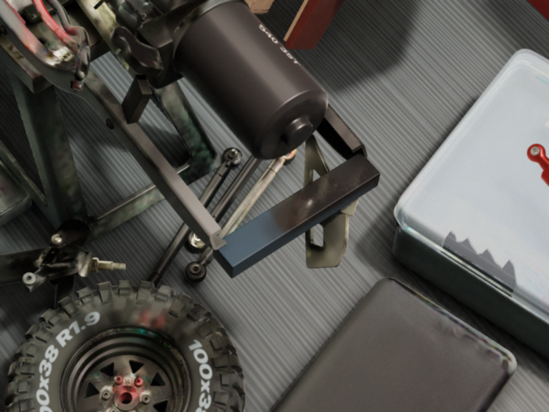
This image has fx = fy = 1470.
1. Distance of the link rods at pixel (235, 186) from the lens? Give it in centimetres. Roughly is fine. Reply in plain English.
68 centimeters from the camera.
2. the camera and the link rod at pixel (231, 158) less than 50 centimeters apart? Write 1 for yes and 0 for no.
0
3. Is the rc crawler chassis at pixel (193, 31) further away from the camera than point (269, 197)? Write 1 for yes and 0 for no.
0
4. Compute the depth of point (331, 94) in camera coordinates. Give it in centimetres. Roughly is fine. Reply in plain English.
Maybe 72 centimeters.
